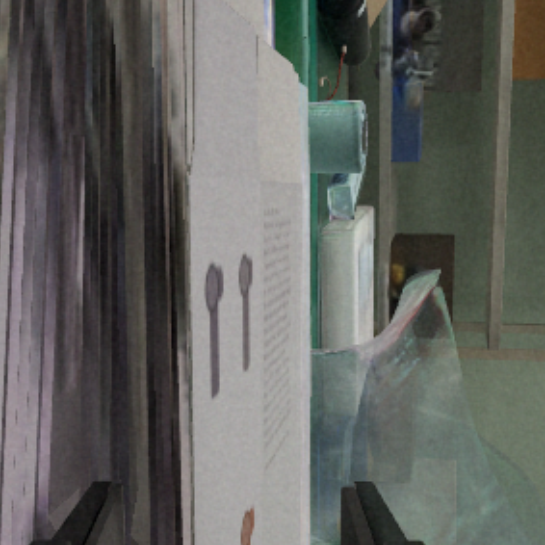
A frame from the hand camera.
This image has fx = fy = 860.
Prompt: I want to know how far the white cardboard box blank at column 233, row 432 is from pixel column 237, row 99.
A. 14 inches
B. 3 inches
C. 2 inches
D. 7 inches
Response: B. 3 inches

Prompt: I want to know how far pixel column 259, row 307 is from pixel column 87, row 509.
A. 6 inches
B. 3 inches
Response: B. 3 inches

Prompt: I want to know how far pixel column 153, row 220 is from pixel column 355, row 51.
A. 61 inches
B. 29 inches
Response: B. 29 inches

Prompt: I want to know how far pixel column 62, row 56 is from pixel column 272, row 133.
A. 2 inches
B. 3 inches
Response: B. 3 inches

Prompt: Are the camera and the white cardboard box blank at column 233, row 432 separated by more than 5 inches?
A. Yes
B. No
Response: A. Yes

